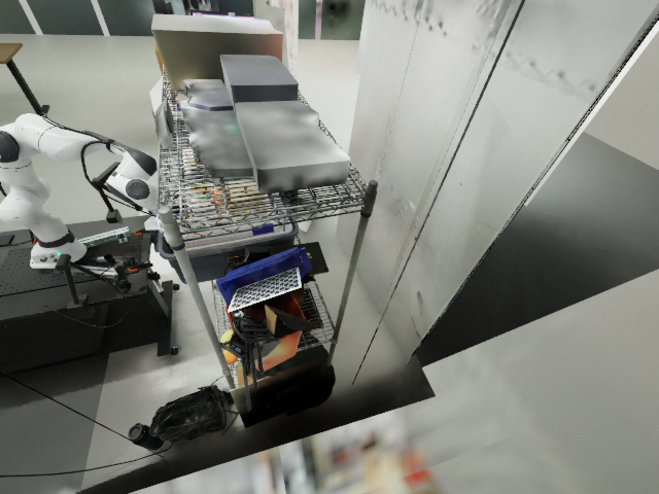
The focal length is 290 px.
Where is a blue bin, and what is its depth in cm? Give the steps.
Pixel: (266, 271)
Endpoints: (221, 292), (308, 258)
Apparent size = sqrt((308 - 221)^2 + (292 - 258)^2) = 93 px
Physical size ≈ 37.2 cm
Depth = focal length * physical size / apparent size = 290 * 37.2 / 93 = 116.0 cm
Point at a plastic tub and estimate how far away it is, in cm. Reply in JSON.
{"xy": [286, 227], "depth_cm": 156.2}
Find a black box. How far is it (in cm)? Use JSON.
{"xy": [288, 324], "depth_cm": 107.3}
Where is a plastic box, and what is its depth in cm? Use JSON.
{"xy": [276, 230], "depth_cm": 142.4}
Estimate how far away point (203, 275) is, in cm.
148.8
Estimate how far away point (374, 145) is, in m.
1.87
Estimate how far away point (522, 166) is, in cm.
100.3
